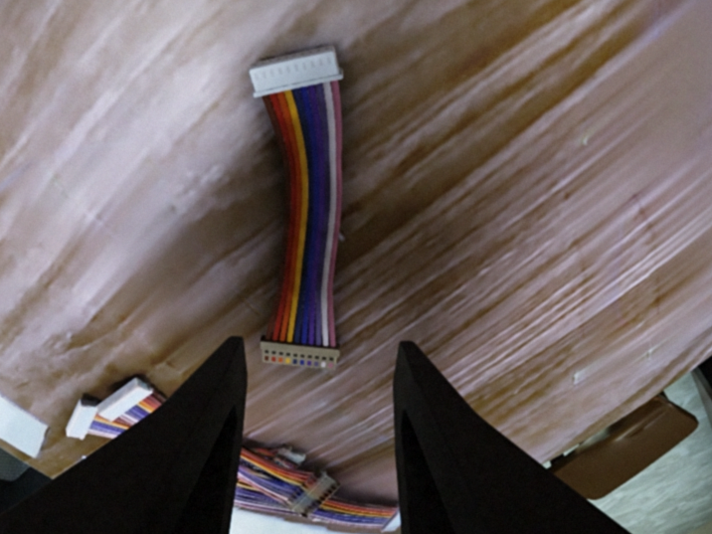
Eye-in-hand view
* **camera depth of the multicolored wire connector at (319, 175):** 13.4cm
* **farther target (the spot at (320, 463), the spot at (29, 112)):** the spot at (320, 463)
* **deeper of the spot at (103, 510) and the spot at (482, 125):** the spot at (482, 125)
